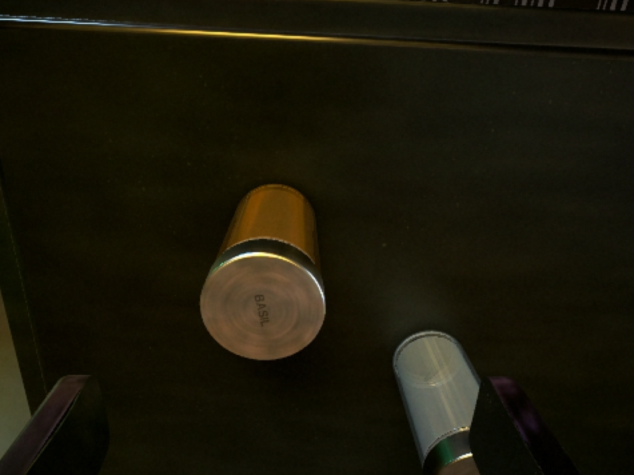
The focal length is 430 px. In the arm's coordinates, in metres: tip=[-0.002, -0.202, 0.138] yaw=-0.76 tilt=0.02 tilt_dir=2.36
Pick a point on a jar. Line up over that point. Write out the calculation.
Jar: at (292, 214)
Where the gripper would land: (293, 285)
Offset right in the picture ≈ 0.000 m
Offset up in the picture ≈ 0.009 m
Picture right, in the arm's axes = (cos(yaw), sin(yaw)) = (cos(-0.76), sin(-0.76)) = (0.725, -0.689)
Picture up, in the arm's axes = (-sin(yaw), cos(yaw)) = (0.689, 0.725)
Move = offset right * picture right + offset up * picture up = 0.000 * (0.725, -0.689) + 0.009 * (0.689, 0.725) = (0.006, 0.007) m
Goal = tip + move = (-0.002, -0.202) + (0.006, 0.007) = (0.004, -0.195) m
Distance to move = sqrt(0.006^2 + 0.007^2) = 0.009 m
Lined up to begin with (within 0.02 m)? 0.009 < 0.02, so yes
